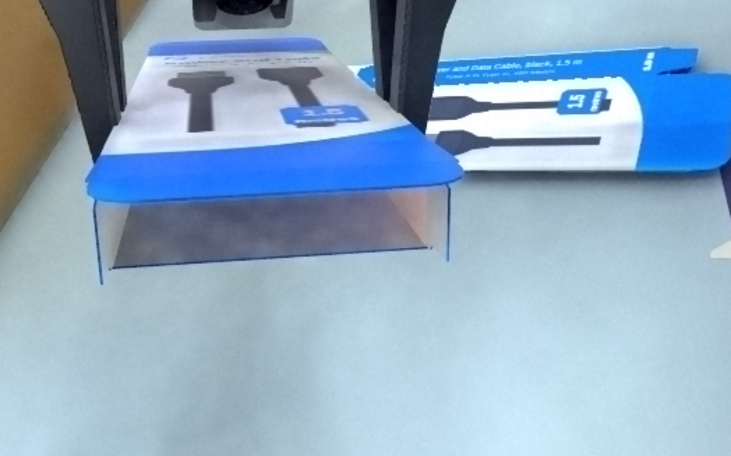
(1) what is distance of the surface at (275, 41) to the camera
[mm]
Solution: 333mm
(2) Give me the depth of the surface at (117, 76). [mm]
Solution: 208mm
(3) Find the depth of the flat carton at (615, 85). [mm]
Solution: 414mm
